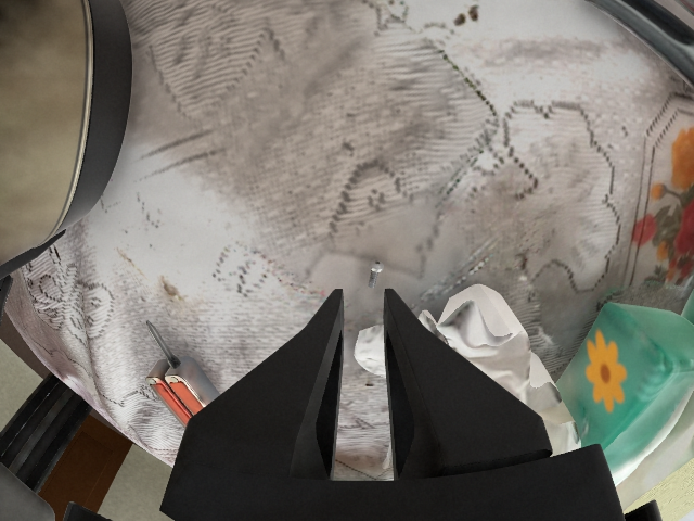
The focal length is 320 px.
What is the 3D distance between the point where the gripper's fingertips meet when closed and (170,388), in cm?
12.3

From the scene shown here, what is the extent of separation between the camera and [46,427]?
291mm

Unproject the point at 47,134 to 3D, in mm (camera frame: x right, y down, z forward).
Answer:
(-95, -40, 63)

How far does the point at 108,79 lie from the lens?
3.24 inches

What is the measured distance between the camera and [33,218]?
2.94 inches

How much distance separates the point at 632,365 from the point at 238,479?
0.16 metres

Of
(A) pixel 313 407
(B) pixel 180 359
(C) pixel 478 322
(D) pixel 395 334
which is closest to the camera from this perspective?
(A) pixel 313 407

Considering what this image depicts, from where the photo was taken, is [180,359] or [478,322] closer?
[478,322]

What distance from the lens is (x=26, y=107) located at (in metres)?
0.05

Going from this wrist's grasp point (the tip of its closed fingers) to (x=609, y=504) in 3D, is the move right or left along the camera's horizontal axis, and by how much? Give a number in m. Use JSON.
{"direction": "right", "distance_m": 0.032}

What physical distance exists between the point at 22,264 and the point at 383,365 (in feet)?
0.60

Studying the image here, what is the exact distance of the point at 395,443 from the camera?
8.5 cm

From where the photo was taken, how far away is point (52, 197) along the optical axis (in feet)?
0.26

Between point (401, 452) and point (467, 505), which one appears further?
point (401, 452)

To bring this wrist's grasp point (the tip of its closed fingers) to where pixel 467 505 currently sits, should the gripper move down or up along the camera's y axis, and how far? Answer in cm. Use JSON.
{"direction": "down", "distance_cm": 1.8}

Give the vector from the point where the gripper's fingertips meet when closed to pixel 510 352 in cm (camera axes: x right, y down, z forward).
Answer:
(6.1, 2.3, 0.0)

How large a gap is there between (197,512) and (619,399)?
0.547ft

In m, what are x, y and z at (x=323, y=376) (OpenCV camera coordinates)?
(-0.005, 0.025, 0.067)

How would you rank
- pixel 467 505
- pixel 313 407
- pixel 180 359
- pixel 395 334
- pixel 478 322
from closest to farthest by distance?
pixel 467 505 < pixel 313 407 < pixel 395 334 < pixel 478 322 < pixel 180 359

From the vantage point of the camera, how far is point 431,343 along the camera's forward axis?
7.0 cm

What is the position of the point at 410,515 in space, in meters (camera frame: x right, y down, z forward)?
(0.008, 0.033, 0.032)

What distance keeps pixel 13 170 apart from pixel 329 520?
0.12 metres

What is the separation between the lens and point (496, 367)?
120 millimetres

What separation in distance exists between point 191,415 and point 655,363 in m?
0.24

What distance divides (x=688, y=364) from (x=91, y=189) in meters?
0.28

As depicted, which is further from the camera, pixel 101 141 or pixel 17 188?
pixel 101 141

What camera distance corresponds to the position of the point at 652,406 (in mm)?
88
